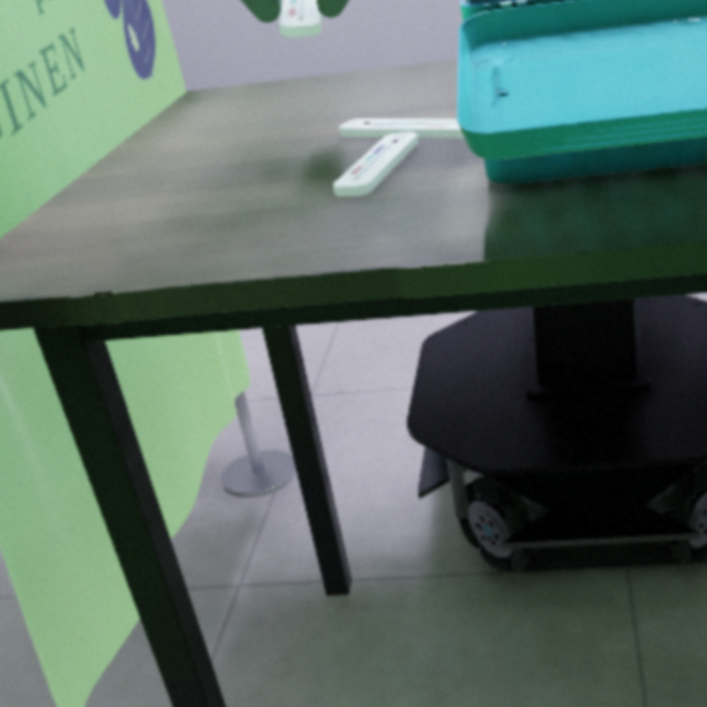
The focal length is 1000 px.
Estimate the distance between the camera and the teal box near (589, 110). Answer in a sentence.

The camera depth at the teal box near (589, 110) is 60.5 cm.

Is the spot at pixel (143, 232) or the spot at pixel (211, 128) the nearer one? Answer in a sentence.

Of the spot at pixel (143, 232) and the spot at pixel (211, 128), nearest the camera position is the spot at pixel (143, 232).

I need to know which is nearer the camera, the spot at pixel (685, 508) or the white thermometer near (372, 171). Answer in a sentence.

Between the spot at pixel (685, 508) and the white thermometer near (372, 171), the lens is nearest to the white thermometer near (372, 171).

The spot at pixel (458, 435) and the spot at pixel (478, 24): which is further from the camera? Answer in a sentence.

Of the spot at pixel (458, 435) and the spot at pixel (478, 24), the more distant from the viewpoint is the spot at pixel (458, 435).

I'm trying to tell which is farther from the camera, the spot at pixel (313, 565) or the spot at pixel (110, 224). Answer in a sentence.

Of the spot at pixel (313, 565) and the spot at pixel (110, 224), the one with the larger depth is the spot at pixel (313, 565).

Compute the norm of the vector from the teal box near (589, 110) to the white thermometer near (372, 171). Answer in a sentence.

The vector from the teal box near (589, 110) to the white thermometer near (372, 171) has a length of 24.3 cm.

